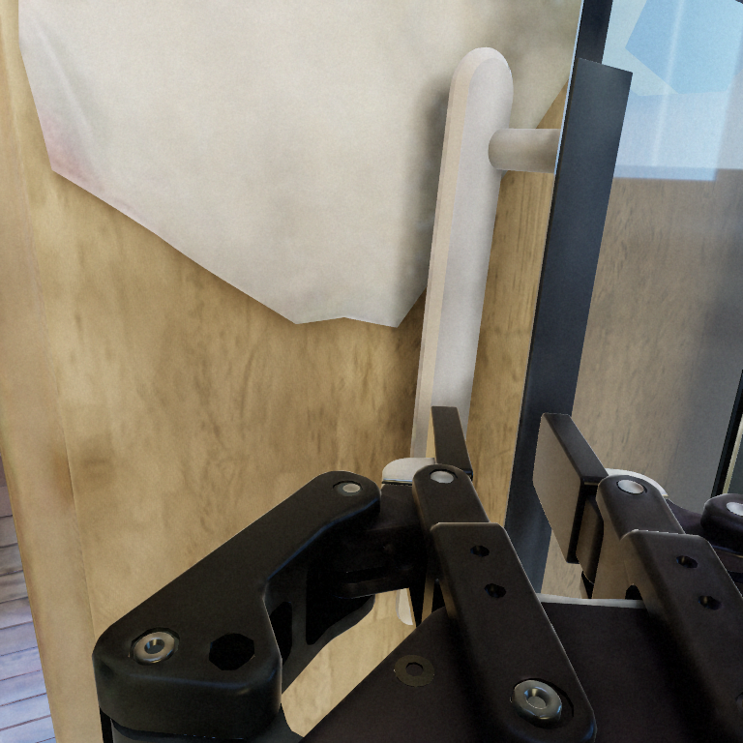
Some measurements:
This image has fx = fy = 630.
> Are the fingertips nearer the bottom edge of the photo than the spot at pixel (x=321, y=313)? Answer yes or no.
yes
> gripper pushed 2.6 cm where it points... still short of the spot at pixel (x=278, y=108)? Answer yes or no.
yes
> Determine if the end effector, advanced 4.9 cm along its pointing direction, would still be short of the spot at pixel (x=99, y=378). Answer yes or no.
no
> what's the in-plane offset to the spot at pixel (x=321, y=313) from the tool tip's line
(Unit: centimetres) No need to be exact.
5 cm left, 2 cm up
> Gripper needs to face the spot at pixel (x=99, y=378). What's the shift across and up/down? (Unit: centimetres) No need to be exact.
12 cm left, 1 cm up
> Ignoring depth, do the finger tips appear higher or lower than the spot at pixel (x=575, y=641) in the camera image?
higher
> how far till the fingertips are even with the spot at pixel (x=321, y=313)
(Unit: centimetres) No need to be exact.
6 cm
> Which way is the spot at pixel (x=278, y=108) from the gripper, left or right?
left
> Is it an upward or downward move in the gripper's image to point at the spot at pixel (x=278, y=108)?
up
